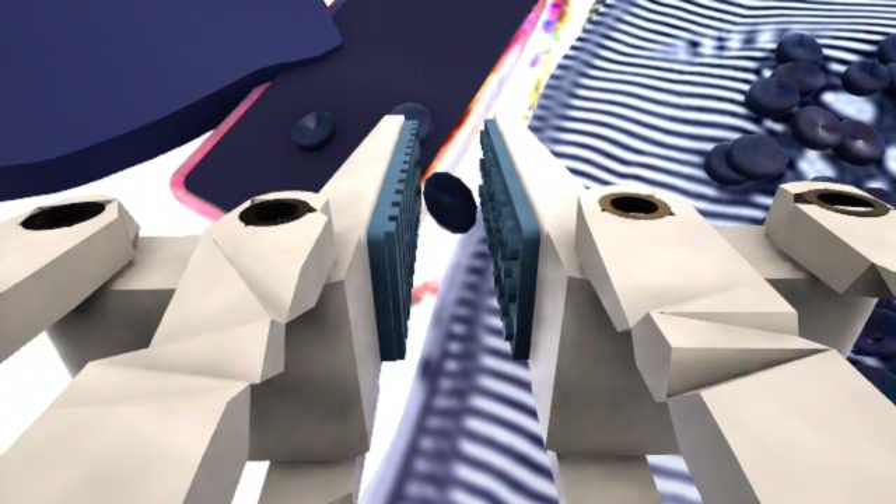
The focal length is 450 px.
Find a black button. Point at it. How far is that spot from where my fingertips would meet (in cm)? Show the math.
Where the fingertips would meet: at (449, 164), depth ≈ 9.9 cm
Black button: at (454, 203), depth ≈ 10.3 cm
Ahead = object depth − fingertip depth = 10.3 − 9.9 = 0.4 cm
Right of the fingertips ≈ 0.1 cm
Down from the fingertips ≈ 0.8 cm
Distance = √(ahead² + right² + down²) = √(0.4² + 0.1² + 0.8²) = 0.9 cm
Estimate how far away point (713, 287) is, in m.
0.030
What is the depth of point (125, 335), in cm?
4.0
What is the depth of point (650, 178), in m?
0.142
